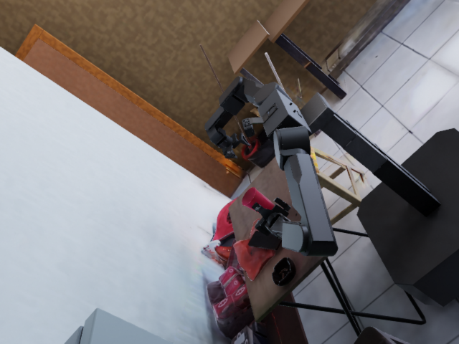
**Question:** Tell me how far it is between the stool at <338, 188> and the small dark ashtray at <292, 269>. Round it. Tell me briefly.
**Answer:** The distance is about 1.0 m.

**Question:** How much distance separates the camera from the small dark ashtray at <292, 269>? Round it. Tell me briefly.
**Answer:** I'd say 1.6 m.

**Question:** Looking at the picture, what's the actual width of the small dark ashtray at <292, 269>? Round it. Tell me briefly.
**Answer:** Close to 0.1 m.

